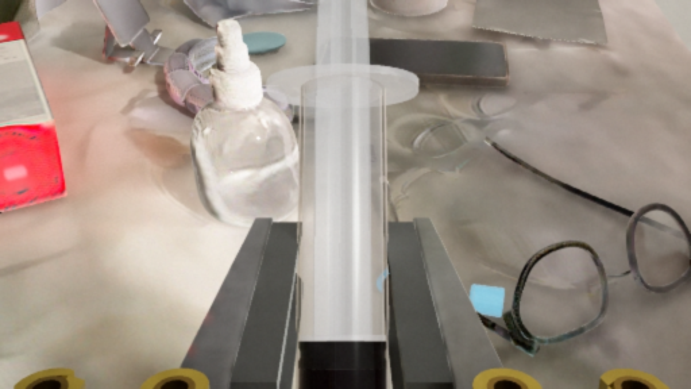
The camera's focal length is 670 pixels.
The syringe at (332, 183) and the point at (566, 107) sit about forty-two centimetres from each other.
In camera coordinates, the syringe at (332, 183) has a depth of fifteen centimetres.
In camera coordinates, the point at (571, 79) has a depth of fifty-seven centimetres.
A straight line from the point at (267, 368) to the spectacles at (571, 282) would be twenty-three centimetres long.
